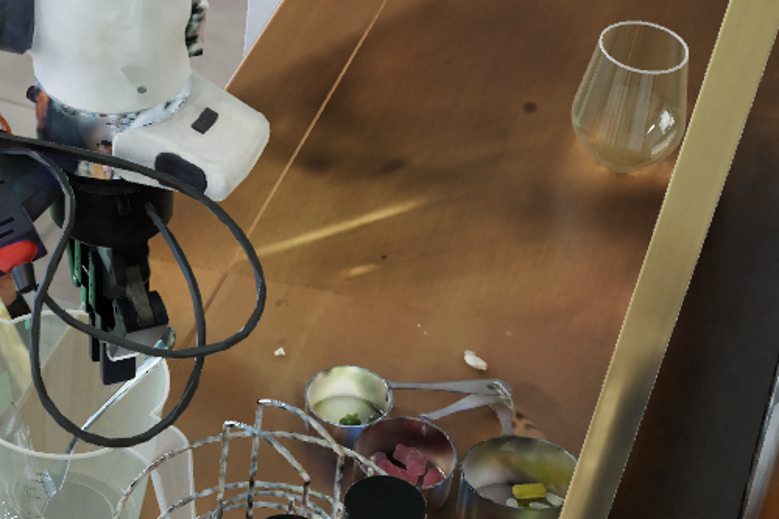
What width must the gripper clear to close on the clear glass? approximately 0.09 m
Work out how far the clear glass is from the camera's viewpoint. approximately 1.82 m
